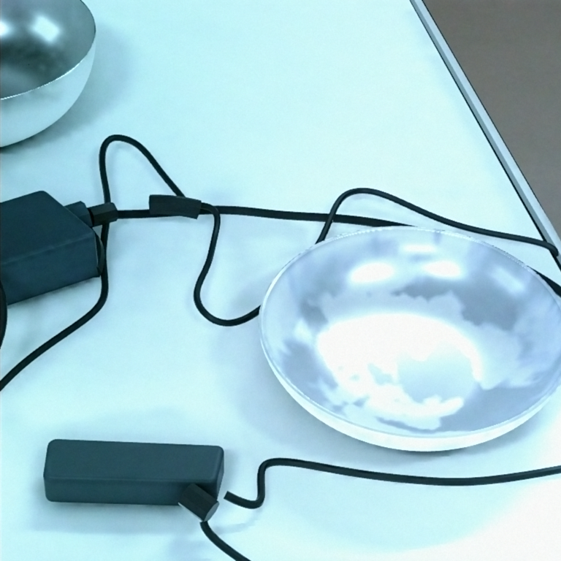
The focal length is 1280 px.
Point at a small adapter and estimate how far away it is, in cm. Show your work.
Pixel: (204, 464)
Opposite edges: (43, 470), (223, 475)
Size in pixels = sqrt((223 - 43)^2 + (475 - 470)^2) = 180 px
Real size: about 7.6 cm
Distance = focal length * real size / size in pixels = 1280 * 7.6 / 180 = 54.0 cm
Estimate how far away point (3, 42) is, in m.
0.830
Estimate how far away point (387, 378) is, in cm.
62.4
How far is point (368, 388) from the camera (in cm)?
61.6
